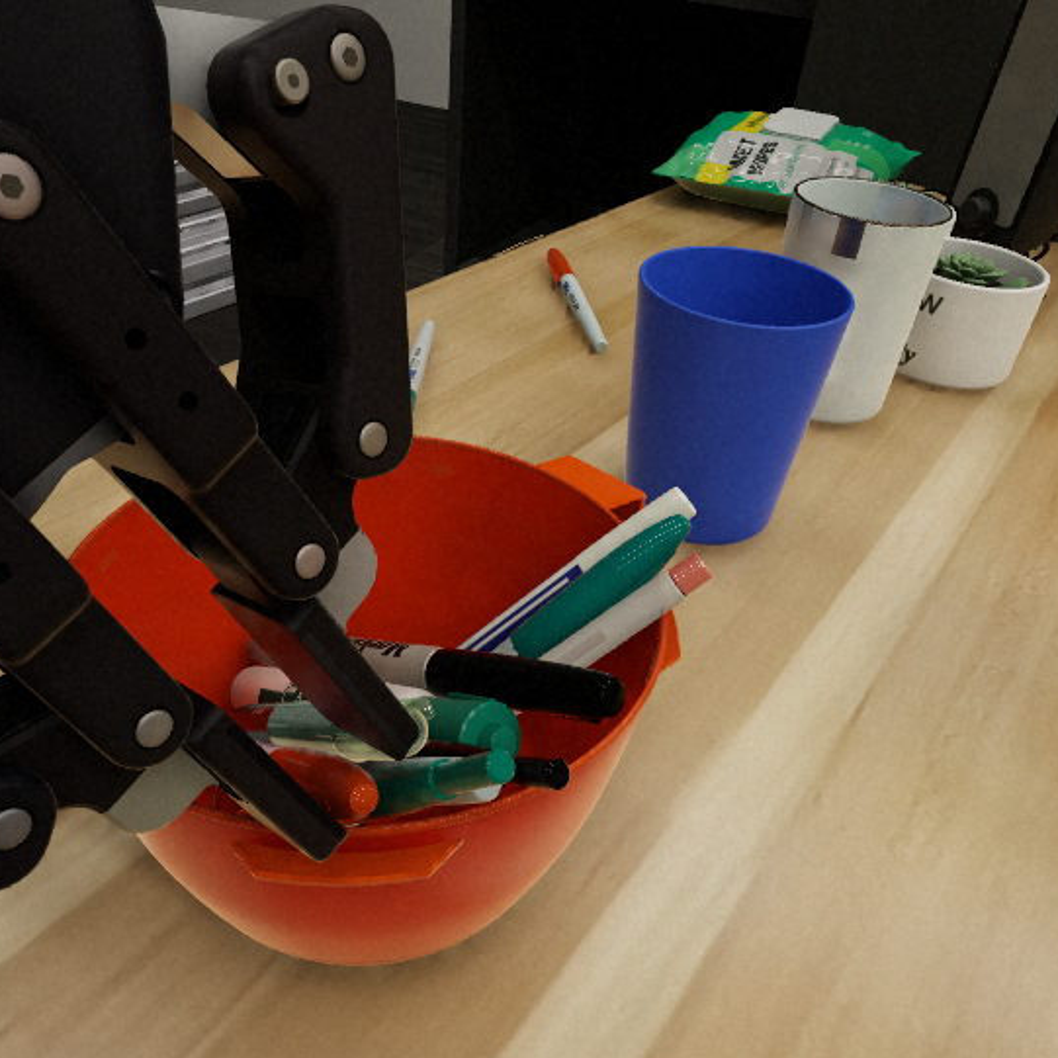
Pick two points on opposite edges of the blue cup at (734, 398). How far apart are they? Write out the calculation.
Real size ~ 6.9 cm
Endpoints: (631, 357), (807, 427)
Size in the image = sqrt((807 - 631)**2 + (427 - 357)**2) = 189 px
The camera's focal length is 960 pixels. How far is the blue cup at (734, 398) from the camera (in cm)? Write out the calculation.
Depth = focal length * real size / size in the image = 960 * 6.9 / 189 = 35.0 cm
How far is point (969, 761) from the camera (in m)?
0.299
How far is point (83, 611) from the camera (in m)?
0.108
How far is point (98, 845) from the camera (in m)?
0.252
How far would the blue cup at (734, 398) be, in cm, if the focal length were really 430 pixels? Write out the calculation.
Depth = focal length * real size / size in the image = 430 * 6.9 / 189 = 15.7 cm
